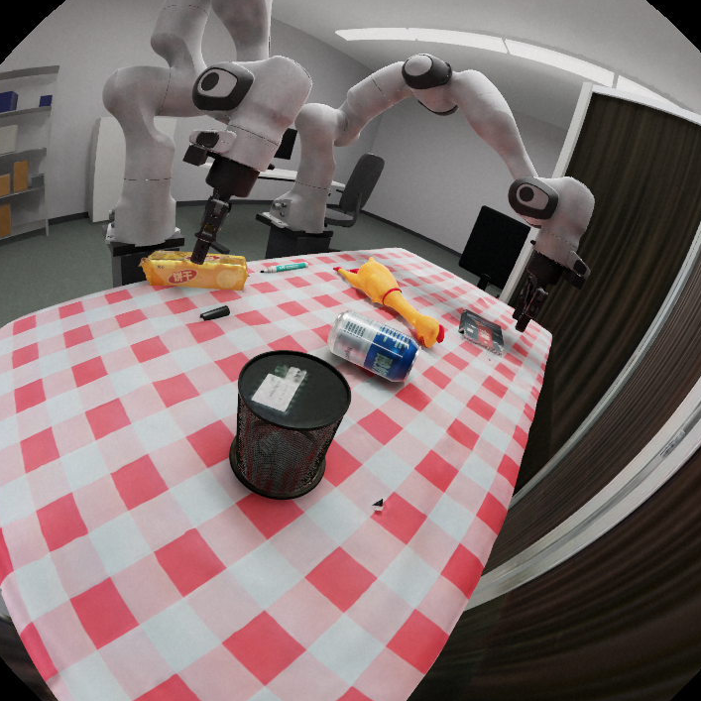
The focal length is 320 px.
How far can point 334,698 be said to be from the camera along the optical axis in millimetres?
115

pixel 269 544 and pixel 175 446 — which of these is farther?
pixel 175 446

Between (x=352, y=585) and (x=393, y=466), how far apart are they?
13.2 cm

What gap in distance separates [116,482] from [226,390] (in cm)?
15.5

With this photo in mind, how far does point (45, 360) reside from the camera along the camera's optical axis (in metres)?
0.258

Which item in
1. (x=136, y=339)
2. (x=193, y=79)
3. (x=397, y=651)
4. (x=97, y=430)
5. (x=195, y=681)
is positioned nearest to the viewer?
(x=195, y=681)

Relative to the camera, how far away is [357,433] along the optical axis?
330 millimetres

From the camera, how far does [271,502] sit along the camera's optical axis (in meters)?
0.237

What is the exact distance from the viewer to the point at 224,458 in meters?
0.257

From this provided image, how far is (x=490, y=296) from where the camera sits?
955 mm

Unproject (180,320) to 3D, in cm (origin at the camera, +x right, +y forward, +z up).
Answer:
(-23.1, 39.3, 4.2)

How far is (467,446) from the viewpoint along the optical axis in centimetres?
35.3

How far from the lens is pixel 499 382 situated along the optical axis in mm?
504

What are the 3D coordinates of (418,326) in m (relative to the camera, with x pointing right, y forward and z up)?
(0.115, 0.529, 0.040)

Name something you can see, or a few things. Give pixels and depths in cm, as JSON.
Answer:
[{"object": "gold biscuit package", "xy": [166, 264], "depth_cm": 43.7}, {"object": "black mesh pen holder", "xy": [278, 449], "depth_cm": 20.6}, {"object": "orange rubber chicken", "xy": [379, 286], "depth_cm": 59.4}, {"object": "dark flat box", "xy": [472, 330], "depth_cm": 62.8}]

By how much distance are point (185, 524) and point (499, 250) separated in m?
2.084

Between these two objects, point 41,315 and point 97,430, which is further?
point 41,315

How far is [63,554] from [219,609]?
0.416 ft
